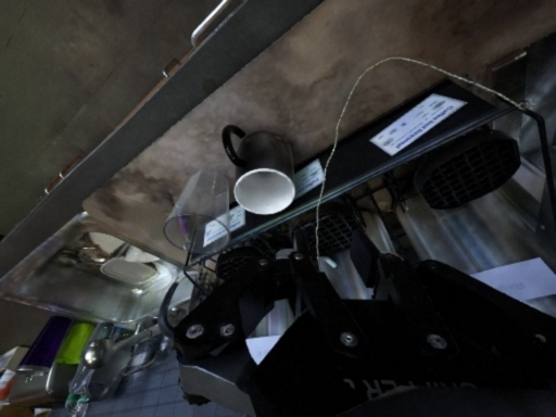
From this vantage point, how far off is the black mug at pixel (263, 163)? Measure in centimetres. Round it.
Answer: 30 centimeters.
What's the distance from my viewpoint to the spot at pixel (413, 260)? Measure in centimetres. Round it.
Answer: 59 centimeters.
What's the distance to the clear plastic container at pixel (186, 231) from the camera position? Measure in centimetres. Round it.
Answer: 38 centimeters.
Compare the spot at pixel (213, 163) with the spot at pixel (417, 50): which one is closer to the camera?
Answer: The spot at pixel (417, 50).
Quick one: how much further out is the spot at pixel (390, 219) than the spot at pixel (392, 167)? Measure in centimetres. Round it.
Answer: 24 centimeters.
